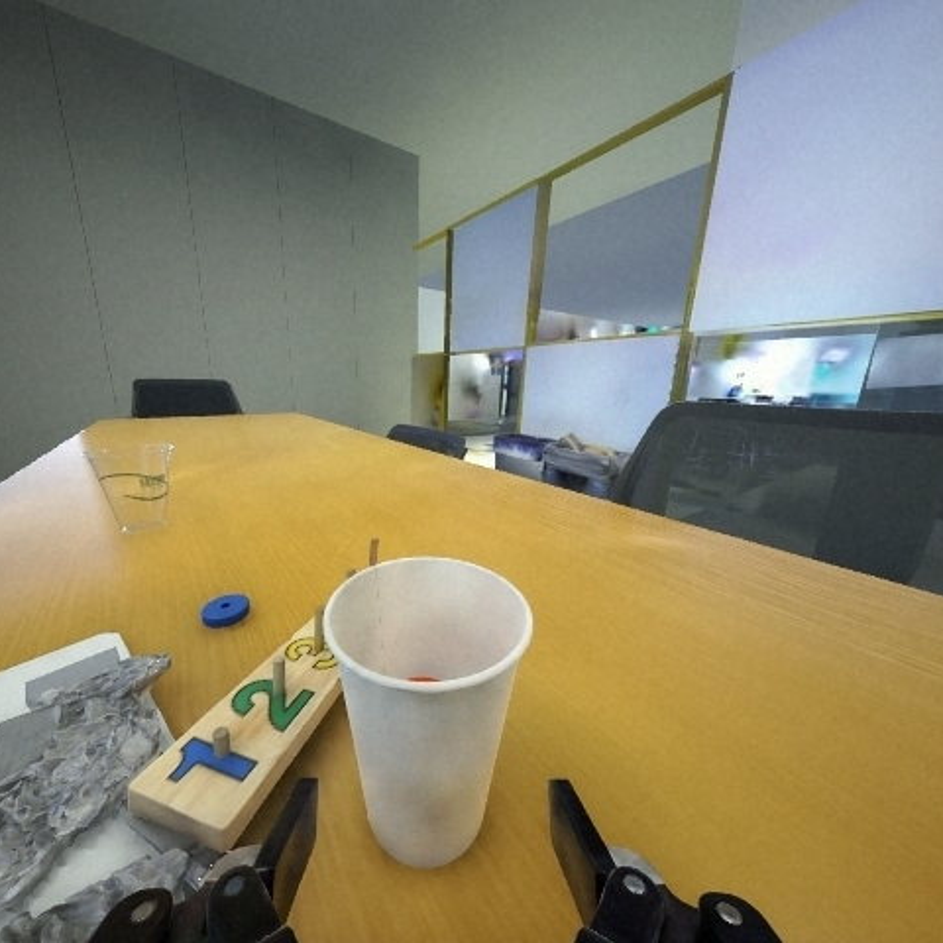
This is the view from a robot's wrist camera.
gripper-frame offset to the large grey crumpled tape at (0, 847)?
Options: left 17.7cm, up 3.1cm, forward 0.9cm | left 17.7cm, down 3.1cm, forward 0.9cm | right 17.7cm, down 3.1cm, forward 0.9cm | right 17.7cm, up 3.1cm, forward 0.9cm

left 17.7cm, down 3.1cm, forward 0.9cm

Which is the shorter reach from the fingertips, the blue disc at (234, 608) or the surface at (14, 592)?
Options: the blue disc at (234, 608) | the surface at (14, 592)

the blue disc at (234, 608)

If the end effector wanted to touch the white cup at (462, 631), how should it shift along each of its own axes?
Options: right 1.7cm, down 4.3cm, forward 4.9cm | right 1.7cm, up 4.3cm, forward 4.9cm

right 1.7cm, up 4.3cm, forward 4.9cm

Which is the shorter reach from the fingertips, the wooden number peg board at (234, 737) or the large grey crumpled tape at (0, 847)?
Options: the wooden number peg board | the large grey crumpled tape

the wooden number peg board

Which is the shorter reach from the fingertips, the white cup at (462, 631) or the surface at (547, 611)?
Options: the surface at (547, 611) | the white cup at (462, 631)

the white cup at (462, 631)

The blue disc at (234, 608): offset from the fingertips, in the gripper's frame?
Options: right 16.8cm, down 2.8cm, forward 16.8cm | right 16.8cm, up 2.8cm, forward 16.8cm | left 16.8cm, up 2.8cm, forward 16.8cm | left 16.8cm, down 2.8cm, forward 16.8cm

left 16.8cm, up 2.8cm, forward 16.8cm

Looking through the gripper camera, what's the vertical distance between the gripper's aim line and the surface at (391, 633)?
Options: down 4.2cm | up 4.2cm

up 4.2cm

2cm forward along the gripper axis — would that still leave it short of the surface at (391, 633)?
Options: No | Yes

Yes

